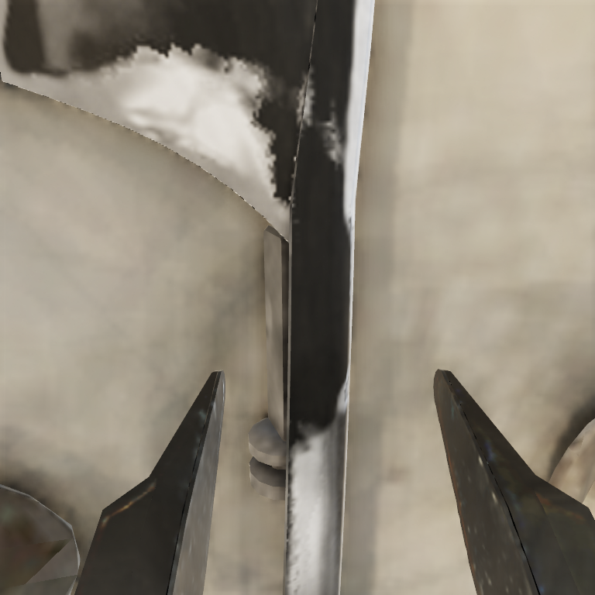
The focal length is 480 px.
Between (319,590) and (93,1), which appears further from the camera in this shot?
(319,590)

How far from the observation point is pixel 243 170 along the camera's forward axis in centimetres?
8.3

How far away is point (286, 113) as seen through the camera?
82 mm

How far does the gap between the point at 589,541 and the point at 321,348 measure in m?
0.053

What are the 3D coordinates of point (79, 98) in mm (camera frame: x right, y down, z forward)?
(-33, -30, 73)

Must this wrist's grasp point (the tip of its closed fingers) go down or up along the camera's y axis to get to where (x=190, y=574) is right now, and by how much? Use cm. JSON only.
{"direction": "down", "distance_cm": 2.3}

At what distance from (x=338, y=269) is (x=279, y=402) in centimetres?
3.9

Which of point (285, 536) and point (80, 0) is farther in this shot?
point (285, 536)

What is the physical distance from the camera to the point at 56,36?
0.226ft

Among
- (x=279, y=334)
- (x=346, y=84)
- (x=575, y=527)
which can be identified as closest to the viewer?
(x=575, y=527)

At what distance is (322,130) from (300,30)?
16 millimetres

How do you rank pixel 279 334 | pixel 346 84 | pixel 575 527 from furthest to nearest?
pixel 279 334 → pixel 346 84 → pixel 575 527

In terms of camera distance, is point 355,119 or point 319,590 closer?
point 355,119

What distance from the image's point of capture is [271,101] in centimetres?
8.0

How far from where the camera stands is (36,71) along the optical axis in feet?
0.229

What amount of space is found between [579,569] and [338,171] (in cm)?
7.0

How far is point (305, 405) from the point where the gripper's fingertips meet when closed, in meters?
0.008

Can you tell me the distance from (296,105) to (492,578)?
81mm

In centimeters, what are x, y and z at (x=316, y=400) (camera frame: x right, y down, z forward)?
(0.4, 2.2, 10.2)

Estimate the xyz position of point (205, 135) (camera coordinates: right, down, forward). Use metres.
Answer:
(-0.015, -0.027, 0.079)

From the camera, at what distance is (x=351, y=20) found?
0.082 metres

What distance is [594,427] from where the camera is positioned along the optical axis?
133 mm

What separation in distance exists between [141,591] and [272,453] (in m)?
0.058

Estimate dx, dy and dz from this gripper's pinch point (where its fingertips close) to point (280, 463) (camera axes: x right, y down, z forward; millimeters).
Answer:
(-11, 24, 15)

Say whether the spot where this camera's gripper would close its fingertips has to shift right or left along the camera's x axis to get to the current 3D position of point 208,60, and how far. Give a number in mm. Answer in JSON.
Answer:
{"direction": "left", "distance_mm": 21}

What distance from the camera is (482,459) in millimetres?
75

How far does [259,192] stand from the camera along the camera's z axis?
0.280 ft
